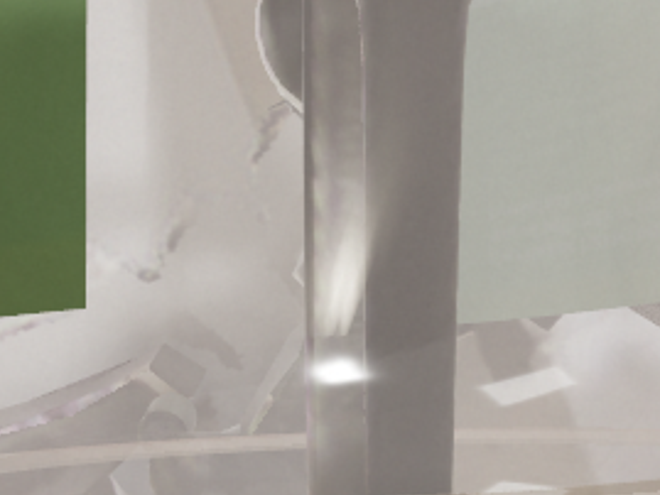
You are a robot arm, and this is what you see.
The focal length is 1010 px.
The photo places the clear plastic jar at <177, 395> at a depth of 0.05 m.
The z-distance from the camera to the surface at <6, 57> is 0.06 m.
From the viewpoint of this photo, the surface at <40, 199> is 0.06 m away.
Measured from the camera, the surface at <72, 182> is 0.06 m away.
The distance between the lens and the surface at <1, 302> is 0.06 m.
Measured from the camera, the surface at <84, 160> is 0.06 m away.
